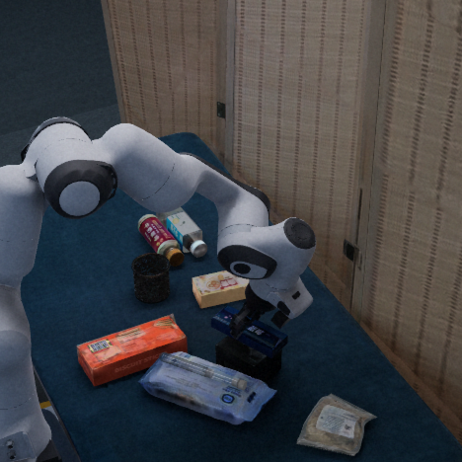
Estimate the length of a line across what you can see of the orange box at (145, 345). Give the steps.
Actual size ~ 23.1 cm
Edge pixels: (81, 367), (183, 333)
Size in the image = sqrt((183 - 81)**2 + (367 - 333)**2) = 108 px
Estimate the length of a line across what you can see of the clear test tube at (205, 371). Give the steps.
Actual size ~ 18.1 cm
Edge pixels: (159, 355), (237, 383)
Size in the image = sqrt((237 - 159)**2 + (383 - 355)**2) = 83 px
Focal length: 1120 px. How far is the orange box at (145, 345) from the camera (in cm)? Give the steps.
Distance = focal length * actual size / size in the image = 1120 * 23.1 / 108 = 239.6 cm
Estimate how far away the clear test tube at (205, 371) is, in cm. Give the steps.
Distance = focal length * actual size / size in the image = 1120 * 18.1 / 83 = 244.2 cm
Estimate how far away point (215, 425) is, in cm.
228.3
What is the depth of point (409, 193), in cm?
237.5
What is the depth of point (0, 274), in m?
1.92
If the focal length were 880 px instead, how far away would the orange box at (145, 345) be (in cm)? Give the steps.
Distance = focal length * actual size / size in the image = 880 * 23.1 / 108 = 188.2 cm
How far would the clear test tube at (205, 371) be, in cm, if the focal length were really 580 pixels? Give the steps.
Distance = focal length * actual size / size in the image = 580 * 18.1 / 83 = 126.5 cm
